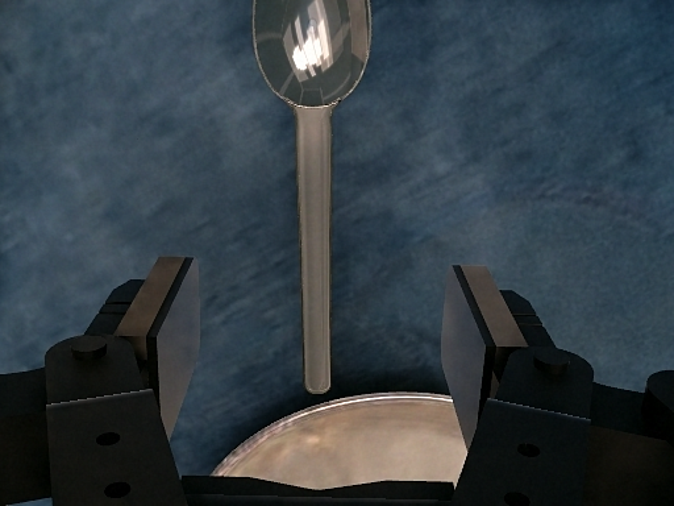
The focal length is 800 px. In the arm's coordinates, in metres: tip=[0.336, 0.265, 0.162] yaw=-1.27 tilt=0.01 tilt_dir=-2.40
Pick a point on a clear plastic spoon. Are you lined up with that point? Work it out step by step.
Clear plastic spoon: at (292, 32)
Spot straight below the gripper: (323, 205)
Error right in the picture ≈ -0.009 m
Error up in the picture ≈ 0.046 m
Picture right, in the arm's axes = (cos(yaw), sin(yaw)) = (cos(-1.27), sin(-1.27)) = (0.296, -0.955)
Picture up, in the arm's axes = (-sin(yaw), cos(yaw)) = (0.955, 0.296)
Move = error right × picture right + error up × picture up = -0.009 × (0.296, -0.955) + 0.046 × (0.955, 0.296) = (0.041, 0.022) m
Goal = tip + move = (0.336, 0.265) + (0.041, 0.022) = (0.377, 0.287) m
Distance to move = √(0.041² + 0.022²) = 0.047 m
Lined up (within 0.02 m)? 0.047 ≥ 0.02, so no
